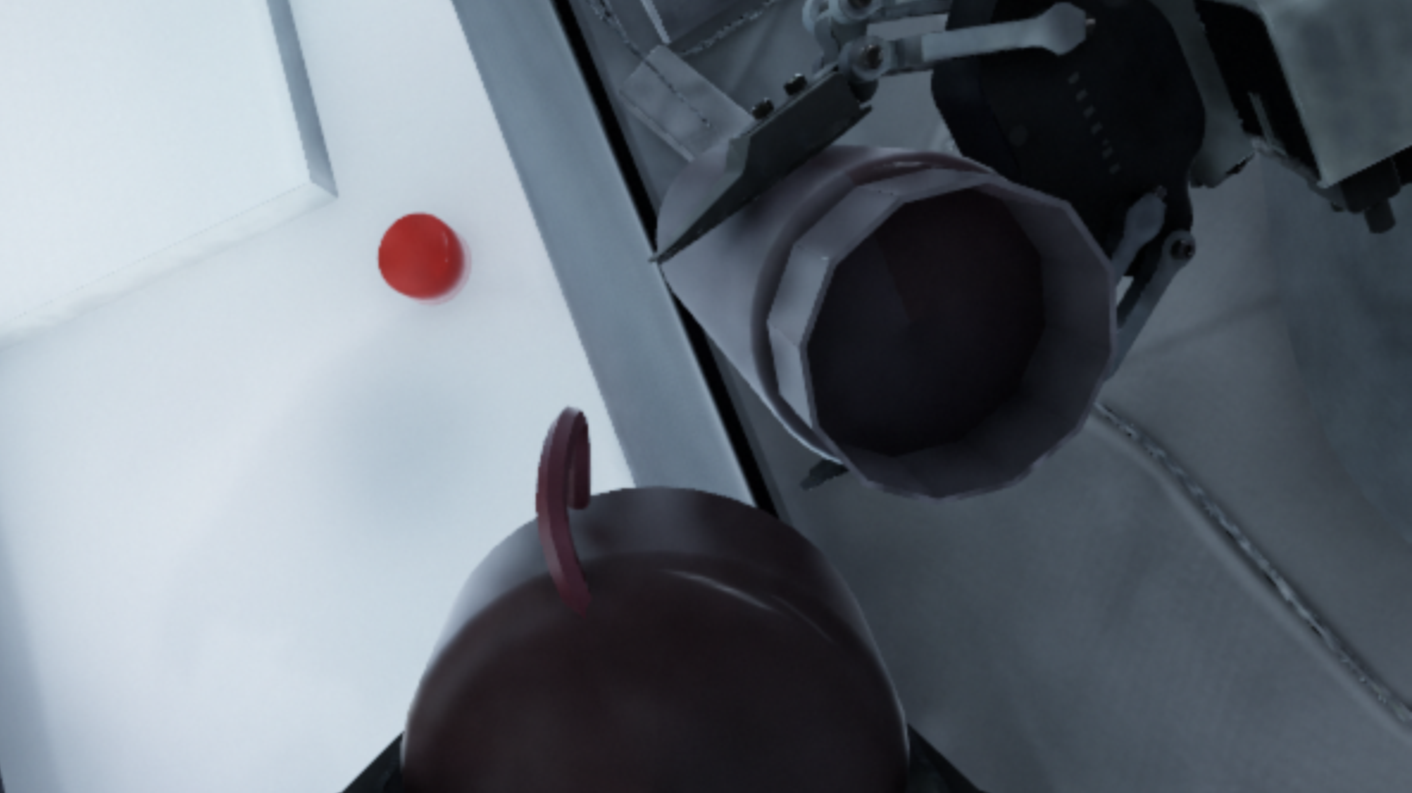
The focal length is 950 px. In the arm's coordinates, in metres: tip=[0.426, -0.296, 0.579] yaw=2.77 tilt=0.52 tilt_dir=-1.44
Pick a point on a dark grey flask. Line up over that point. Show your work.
Dark grey flask: pixel (932, 334)
Going straight down, the gripper lands at: (853, 606)
Error right in the image: about 0.048 m
Error up in the image: about 0.073 m
Image right, in the arm's axes = (cos(yaw), sin(yaw)) = (cos(2.77), sin(2.77)) = (-0.932, 0.363)
Image up, in the arm's axes = (-sin(yaw), cos(yaw)) = (-0.363, -0.932)
Move = error right * image right + error up * image up = 0.048 * (-0.932, 0.363) + 0.073 * (-0.363, -0.932) = (-0.071, -0.051) m
New position = tip + move = (0.426, -0.296) + (-0.071, -0.051) = (0.355, -0.347) m
Distance to move = sqrt((-0.071)^2 + (-0.051)^2) = 0.087 m
Lined up to begin with (within 0.02 m)? 0.087 >= 0.02, so no
